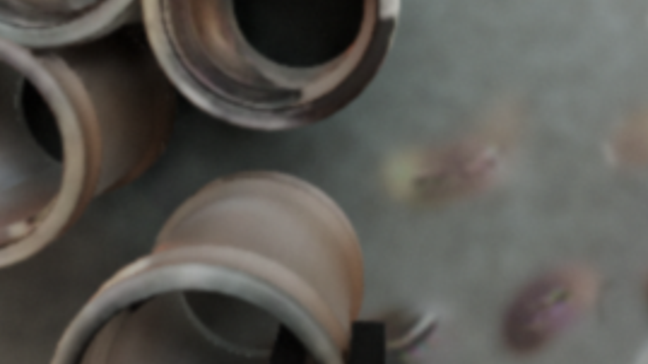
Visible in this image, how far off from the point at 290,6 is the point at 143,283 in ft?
0.419

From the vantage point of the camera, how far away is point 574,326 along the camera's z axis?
0.259 meters

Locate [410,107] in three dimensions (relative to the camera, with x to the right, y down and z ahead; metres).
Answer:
(0.028, -0.024, 0.245)

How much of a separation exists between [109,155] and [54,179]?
0.044 meters

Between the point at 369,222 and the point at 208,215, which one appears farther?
the point at 369,222

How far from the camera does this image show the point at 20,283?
0.271 m

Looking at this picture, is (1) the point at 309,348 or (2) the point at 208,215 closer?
(1) the point at 309,348

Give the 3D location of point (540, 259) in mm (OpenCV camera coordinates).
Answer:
(71, 25, 254)

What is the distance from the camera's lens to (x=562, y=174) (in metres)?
0.247

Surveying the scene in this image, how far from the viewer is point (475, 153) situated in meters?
0.247

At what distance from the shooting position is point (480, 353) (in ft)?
0.866

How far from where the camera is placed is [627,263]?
0.827 ft

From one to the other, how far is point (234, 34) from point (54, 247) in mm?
104

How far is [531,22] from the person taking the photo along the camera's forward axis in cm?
23.6

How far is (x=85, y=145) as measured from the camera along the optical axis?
0.179 metres

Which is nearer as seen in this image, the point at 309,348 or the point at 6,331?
the point at 309,348

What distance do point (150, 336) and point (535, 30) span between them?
5.69 inches
